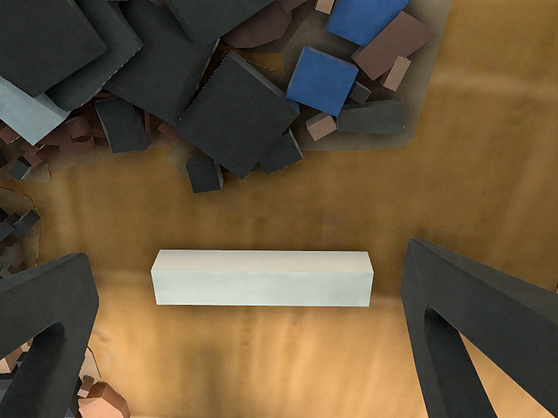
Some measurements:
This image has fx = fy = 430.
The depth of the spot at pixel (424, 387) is 7.9 centimeters.
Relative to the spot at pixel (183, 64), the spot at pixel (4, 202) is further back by 2.2 centimeters.
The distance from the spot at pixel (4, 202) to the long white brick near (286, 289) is 6.5 centimeters.
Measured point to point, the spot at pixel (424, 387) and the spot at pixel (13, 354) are 10.3 centimeters apart.
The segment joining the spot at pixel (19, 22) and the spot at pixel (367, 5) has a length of 5.3 centimeters.
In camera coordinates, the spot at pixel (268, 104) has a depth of 7.6 centimeters.
